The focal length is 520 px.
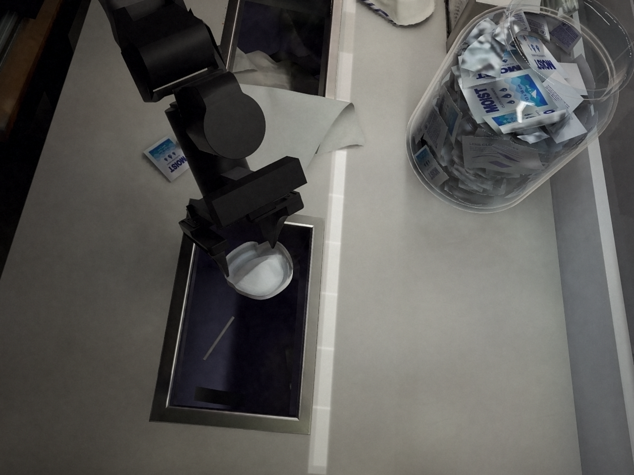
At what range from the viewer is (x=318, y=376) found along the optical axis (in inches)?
25.62

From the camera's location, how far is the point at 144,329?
0.64m

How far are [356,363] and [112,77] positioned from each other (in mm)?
534

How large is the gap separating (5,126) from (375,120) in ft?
1.88

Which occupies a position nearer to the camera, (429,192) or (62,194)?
(62,194)

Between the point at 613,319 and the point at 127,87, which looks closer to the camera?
the point at 613,319

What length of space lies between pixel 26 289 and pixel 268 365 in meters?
0.50

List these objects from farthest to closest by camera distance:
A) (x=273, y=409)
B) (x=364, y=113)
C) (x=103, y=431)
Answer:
(x=273, y=409)
(x=364, y=113)
(x=103, y=431)

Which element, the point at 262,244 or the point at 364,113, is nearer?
the point at 262,244

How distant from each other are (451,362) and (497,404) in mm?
77

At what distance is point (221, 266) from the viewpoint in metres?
0.59

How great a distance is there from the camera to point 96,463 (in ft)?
1.88

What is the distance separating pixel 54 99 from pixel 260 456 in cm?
92.9

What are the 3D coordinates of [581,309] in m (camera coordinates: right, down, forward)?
(0.359, 0.098, 0.709)

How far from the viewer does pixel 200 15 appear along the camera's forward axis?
0.83m

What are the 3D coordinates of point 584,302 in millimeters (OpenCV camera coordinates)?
(360, 87, 705)

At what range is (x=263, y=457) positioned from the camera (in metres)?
0.60

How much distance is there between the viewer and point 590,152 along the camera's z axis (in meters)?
0.74

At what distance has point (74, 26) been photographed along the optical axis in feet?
5.93

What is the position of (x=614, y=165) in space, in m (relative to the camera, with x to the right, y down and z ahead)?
(0.403, -0.098, 0.708)

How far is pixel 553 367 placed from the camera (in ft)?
2.34

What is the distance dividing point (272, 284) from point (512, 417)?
1.177ft

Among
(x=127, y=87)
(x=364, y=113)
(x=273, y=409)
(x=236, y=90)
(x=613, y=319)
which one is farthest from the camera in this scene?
(x=273, y=409)
